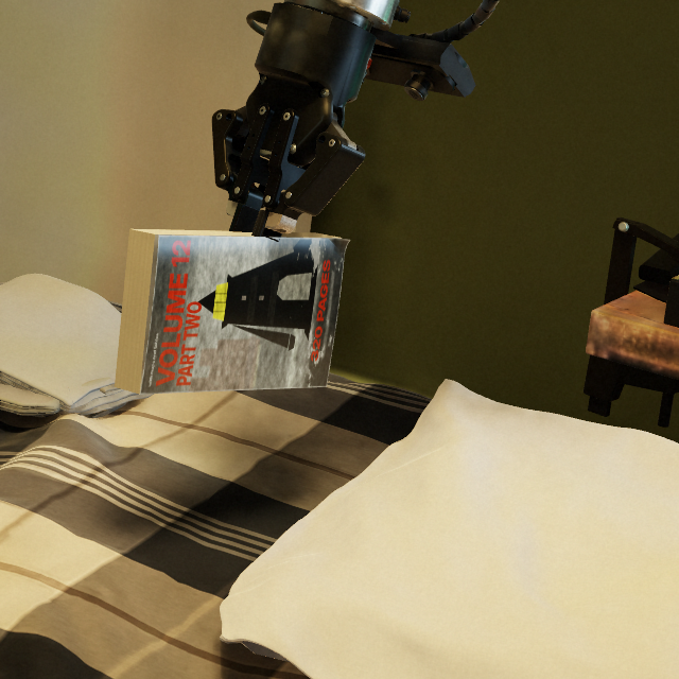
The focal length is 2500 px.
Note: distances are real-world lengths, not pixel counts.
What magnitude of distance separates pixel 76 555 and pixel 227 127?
0.314m

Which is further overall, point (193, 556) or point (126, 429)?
point (126, 429)

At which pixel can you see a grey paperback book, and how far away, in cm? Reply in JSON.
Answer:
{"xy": [283, 308], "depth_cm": 171.6}

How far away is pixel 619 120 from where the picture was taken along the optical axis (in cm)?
342.1

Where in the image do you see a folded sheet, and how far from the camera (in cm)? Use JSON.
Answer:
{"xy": [9, 399], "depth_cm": 188.7}

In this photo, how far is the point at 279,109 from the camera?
170.4 centimetres

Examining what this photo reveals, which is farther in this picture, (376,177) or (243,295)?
(376,177)

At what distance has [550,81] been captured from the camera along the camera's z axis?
3.459 meters

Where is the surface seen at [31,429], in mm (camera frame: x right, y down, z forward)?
(-234, 68, 1895)

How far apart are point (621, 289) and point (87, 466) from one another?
552 mm

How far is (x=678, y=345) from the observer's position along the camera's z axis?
2019 mm

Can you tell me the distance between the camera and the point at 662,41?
3364mm

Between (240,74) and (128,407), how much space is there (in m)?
1.581

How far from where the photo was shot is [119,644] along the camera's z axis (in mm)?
1563

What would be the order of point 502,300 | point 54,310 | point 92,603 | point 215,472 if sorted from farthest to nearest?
point 502,300
point 54,310
point 215,472
point 92,603

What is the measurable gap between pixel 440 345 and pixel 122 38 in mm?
639

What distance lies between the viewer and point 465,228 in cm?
357.6

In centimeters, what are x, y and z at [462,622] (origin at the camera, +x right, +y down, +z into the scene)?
(7.5, 17.2, 152.2)

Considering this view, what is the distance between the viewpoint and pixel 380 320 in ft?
12.075
